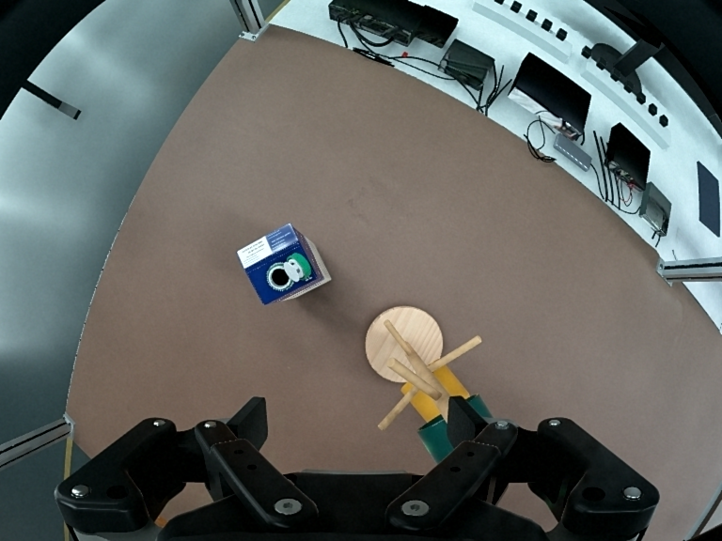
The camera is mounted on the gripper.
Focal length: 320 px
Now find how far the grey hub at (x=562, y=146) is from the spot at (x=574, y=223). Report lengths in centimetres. Approximately 16.7 centimetres
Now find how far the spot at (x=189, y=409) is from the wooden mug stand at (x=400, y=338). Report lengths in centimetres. Approximately 46.6 centimetres
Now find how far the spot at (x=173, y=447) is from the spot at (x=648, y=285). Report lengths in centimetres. Approximately 89.3 centimetres
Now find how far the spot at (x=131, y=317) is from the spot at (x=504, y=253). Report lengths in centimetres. Approximately 77.0 centimetres
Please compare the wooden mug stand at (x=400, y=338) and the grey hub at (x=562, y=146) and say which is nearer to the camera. The wooden mug stand
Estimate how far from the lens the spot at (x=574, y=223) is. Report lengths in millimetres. Approximately 567 millimetres
